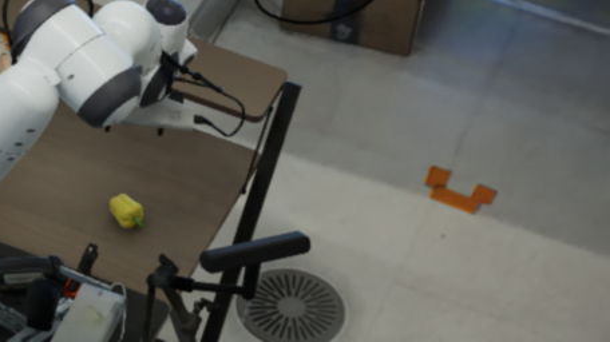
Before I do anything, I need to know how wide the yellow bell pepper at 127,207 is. 6 cm.
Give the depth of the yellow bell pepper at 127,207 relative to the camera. 451 cm.
